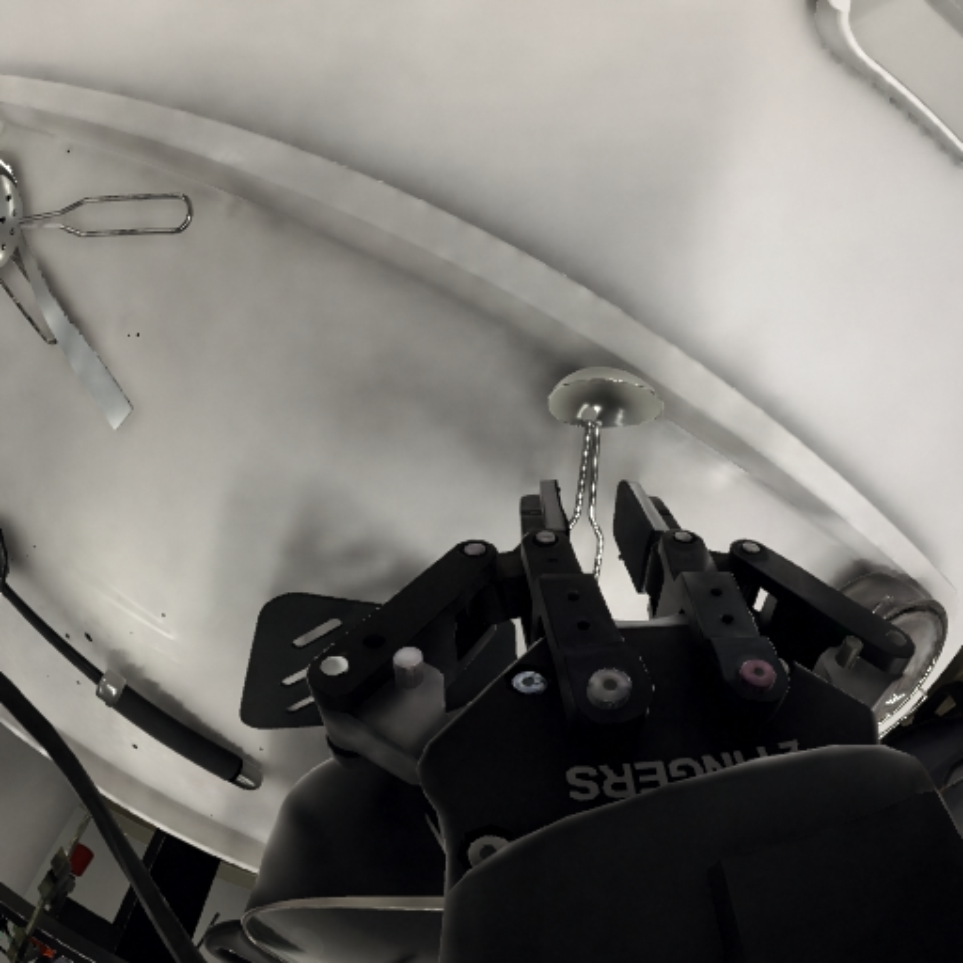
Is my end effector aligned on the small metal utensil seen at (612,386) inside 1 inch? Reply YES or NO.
NO
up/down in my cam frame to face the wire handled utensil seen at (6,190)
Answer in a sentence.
Shift up, then it points at the wire handled utensil seen at (6,190).
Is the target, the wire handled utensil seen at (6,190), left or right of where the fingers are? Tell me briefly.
Should be left.
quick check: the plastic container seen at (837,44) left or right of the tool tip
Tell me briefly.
From what I can see, right.
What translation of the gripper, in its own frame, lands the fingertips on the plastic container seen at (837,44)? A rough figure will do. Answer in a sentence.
In the tool frame, the offset from the fingertips to the plastic container seen at (837,44) is 4 inches to the right, 8 inches up and 1 inch forward.
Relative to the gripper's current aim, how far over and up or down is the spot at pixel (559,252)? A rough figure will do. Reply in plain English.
0 inches to the left and 3 inches up, then it's aligned.
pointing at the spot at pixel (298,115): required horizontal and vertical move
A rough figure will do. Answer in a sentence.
Correction is 4 inches to the left and 6 inches up.
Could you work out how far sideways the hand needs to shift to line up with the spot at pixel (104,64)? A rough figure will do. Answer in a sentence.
My estimate is 8 inches to the left.
